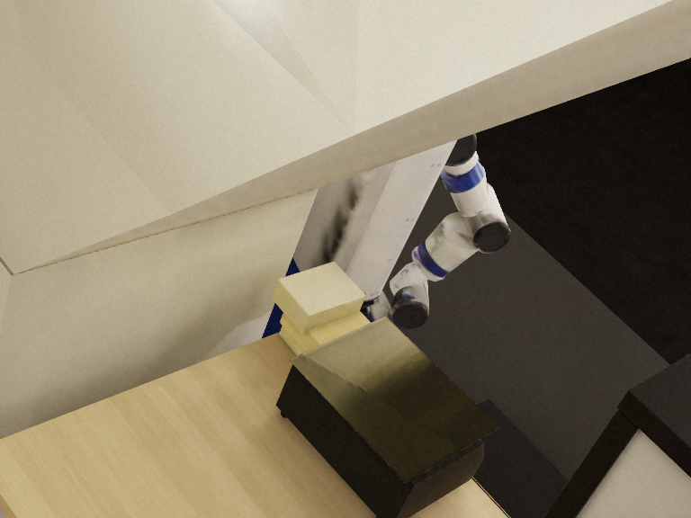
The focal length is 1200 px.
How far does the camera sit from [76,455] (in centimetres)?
220.0

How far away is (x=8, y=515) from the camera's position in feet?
6.86

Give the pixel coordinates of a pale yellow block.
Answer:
[300,300]

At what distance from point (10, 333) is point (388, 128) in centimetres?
116.2

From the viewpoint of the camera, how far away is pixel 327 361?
2.32 meters

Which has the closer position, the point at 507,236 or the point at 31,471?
the point at 31,471

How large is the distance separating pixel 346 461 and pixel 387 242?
0.65 m

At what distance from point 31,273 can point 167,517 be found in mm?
498

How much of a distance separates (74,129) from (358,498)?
3.092 ft

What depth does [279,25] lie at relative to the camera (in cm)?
121.0

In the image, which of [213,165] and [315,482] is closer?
[213,165]

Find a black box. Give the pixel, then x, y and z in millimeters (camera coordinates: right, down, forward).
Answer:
[384, 421], at (73, 303, 2247)

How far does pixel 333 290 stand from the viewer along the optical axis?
253.0 centimetres

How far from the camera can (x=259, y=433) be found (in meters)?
2.38

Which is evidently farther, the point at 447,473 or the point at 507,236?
the point at 507,236

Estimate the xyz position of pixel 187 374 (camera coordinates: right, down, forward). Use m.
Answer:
(-0.319, 0.234, 2.433)

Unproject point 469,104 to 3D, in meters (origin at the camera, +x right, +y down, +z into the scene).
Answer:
(0.133, -0.166, 1.292)

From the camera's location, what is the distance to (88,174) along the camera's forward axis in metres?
1.81

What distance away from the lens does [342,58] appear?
1.16 m
